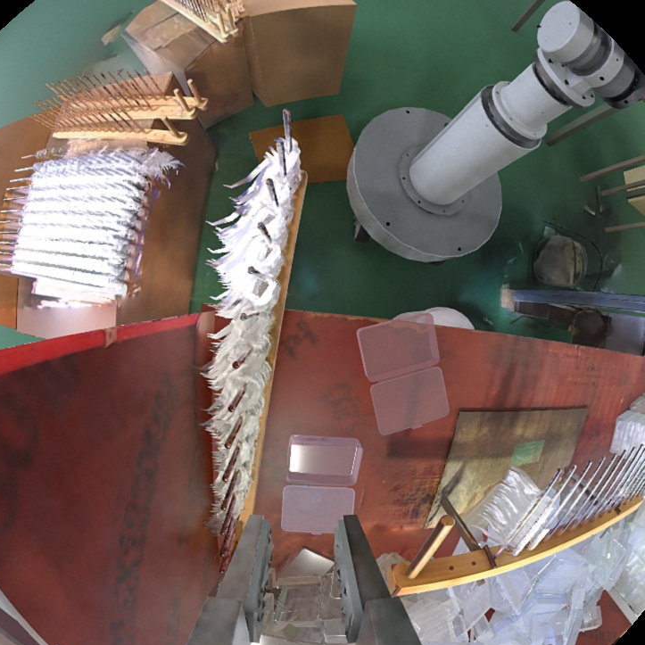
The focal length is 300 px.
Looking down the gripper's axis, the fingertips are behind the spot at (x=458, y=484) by 0.263 m.
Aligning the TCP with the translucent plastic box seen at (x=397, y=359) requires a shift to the right.
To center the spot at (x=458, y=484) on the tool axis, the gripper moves 0.224 m to the right and 0.156 m down.
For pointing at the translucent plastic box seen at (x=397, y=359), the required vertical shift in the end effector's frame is up.
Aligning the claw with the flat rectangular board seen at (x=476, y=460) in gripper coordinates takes 0.245 m to the right and 0.119 m down.
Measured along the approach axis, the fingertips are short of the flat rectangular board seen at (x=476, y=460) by 0.260 m.
